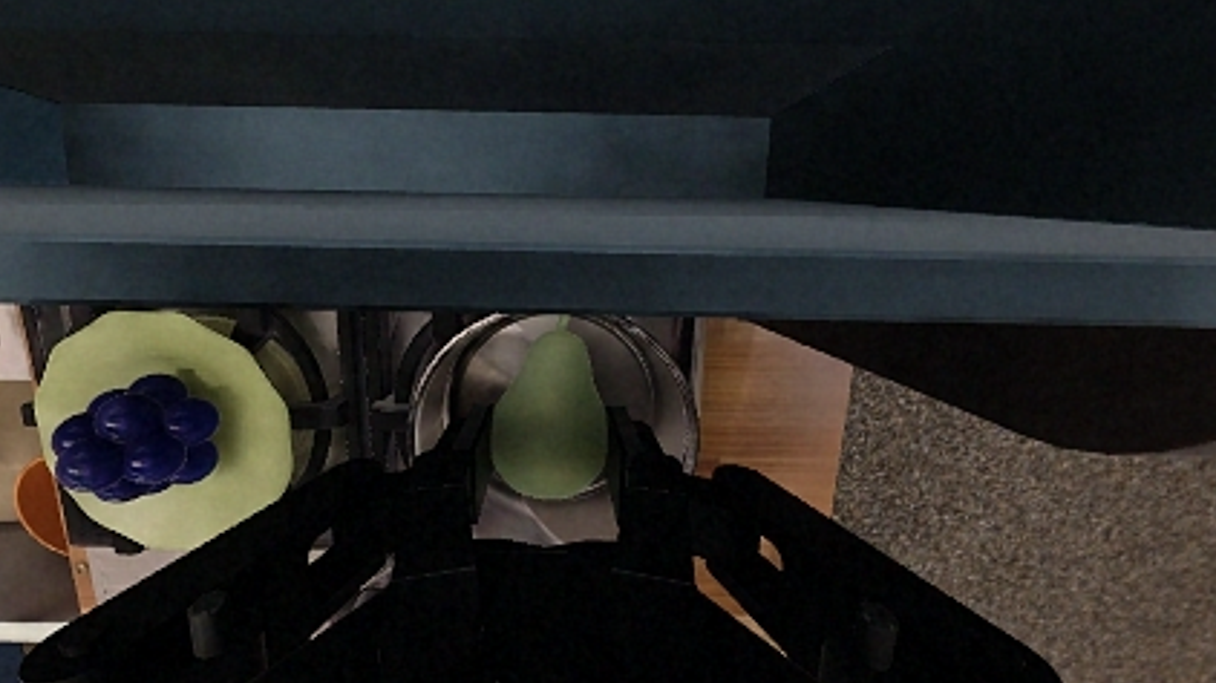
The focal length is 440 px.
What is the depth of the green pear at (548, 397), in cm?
14.0
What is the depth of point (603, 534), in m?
0.16
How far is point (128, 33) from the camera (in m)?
0.09
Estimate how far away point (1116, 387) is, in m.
0.07
